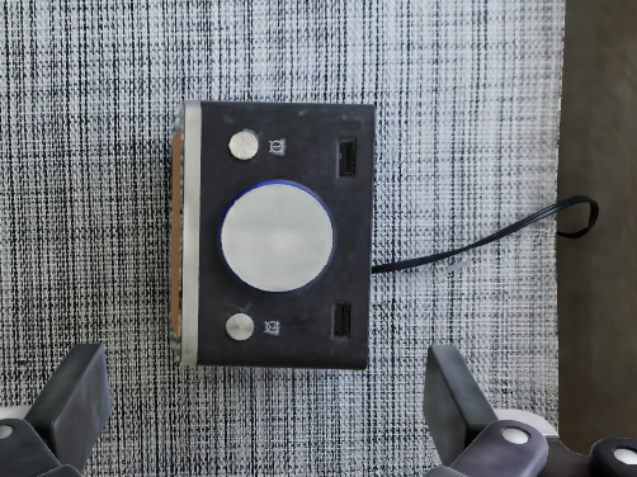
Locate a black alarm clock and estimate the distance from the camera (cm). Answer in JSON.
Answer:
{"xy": [241, 218], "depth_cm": 21.2}

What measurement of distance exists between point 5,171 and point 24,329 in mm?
74

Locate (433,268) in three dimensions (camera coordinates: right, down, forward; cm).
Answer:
(5.3, 1.4, 28.7)

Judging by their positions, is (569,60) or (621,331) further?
(569,60)

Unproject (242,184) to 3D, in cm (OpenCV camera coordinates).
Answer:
(-2.7, -1.9, 21.5)

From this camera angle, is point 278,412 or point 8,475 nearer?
point 8,475

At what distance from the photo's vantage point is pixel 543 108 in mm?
287

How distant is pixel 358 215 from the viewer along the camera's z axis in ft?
0.717

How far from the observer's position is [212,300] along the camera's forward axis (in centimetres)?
21.7

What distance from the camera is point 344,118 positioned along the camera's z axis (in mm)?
217

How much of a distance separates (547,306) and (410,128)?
0.344 ft

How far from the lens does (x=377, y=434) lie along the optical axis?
0.290 metres

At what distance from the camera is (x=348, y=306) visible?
22.1cm

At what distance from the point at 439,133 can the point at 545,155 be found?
50 millimetres

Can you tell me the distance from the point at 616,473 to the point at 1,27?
0.947 ft

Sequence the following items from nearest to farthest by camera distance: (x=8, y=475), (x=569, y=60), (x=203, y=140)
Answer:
(x=8, y=475), (x=203, y=140), (x=569, y=60)

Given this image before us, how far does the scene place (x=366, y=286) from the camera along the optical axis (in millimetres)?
220

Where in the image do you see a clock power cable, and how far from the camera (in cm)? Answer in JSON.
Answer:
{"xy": [386, 268], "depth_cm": 28.1}

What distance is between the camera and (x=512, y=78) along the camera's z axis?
0.935 feet
